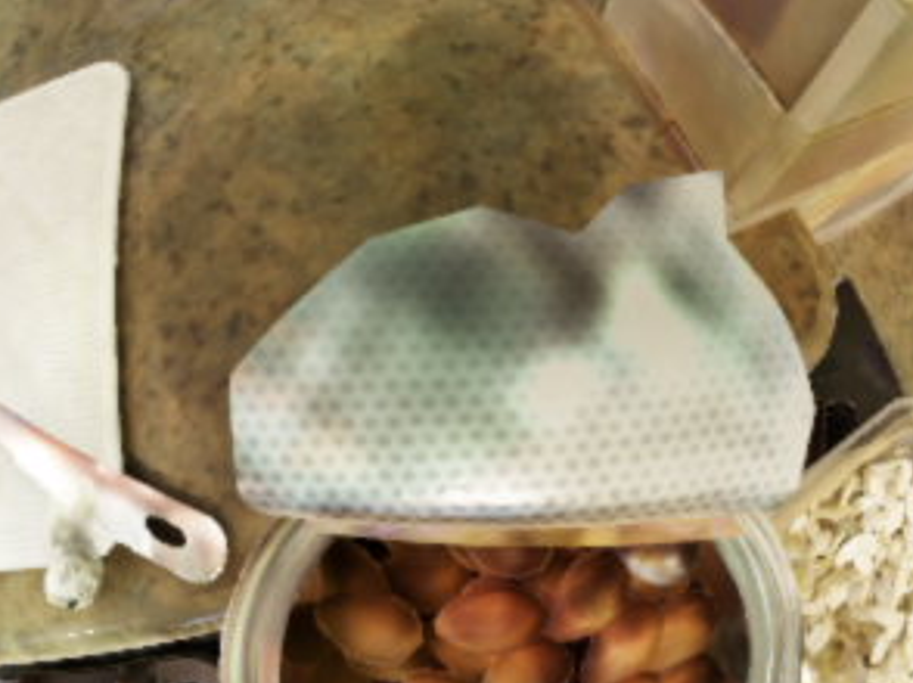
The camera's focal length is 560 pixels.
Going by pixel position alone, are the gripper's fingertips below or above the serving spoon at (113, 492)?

Below

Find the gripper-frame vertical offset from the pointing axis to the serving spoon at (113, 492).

Down 0.020m

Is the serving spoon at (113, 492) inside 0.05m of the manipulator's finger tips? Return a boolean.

False

